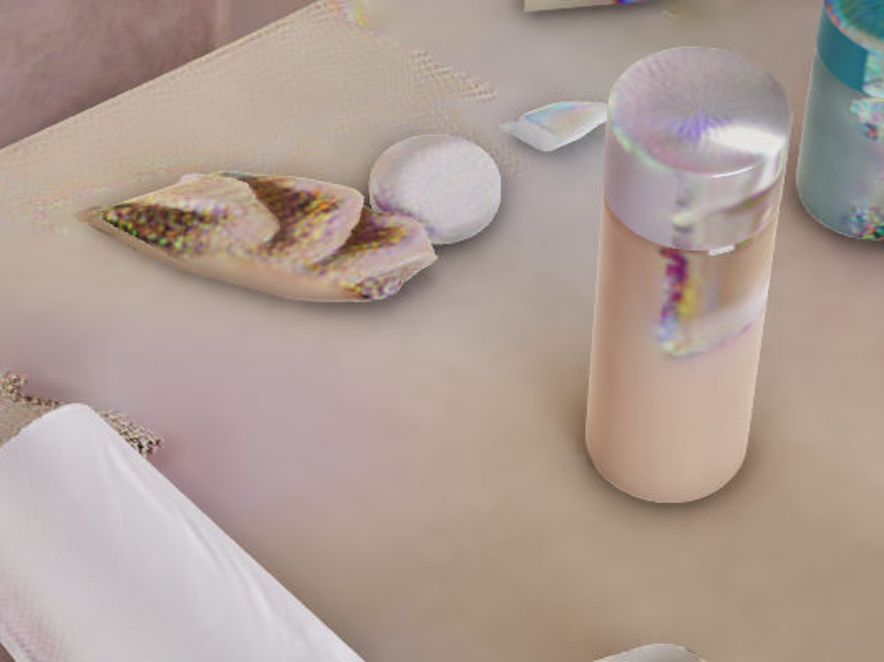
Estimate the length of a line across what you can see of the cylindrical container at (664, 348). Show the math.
Actual size ≈ 6.4 cm
Opposite edges: (592, 341), (757, 359)
Apparent size = √((757 - 592)² + (359 - 341)²) = 166 px
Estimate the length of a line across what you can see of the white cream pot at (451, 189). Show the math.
Actual size ≈ 5.8 cm
Opposite edges: (383, 153), (493, 216)
Apparent size = √((493 - 383)² + (216 - 153)²) = 127 px
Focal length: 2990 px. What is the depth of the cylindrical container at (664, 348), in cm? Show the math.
Depth = focal length × actual size / apparent size = 2990 × 6.4 / 166 = 115.3 cm
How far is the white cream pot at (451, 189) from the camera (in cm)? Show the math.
Depth = focal length × actual size / apparent size = 2990 × 5.8 / 127 = 136.6 cm
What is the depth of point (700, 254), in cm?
109.2
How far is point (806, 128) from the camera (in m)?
1.281
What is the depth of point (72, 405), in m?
1.198
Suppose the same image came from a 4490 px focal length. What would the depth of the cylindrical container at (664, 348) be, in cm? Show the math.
Depth = focal length × actual size / apparent size = 4490 × 6.4 / 166 = 173.1 cm
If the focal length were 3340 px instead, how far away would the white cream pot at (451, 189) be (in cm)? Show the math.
Depth = focal length × actual size / apparent size = 3340 × 5.8 / 127 = 152.5 cm
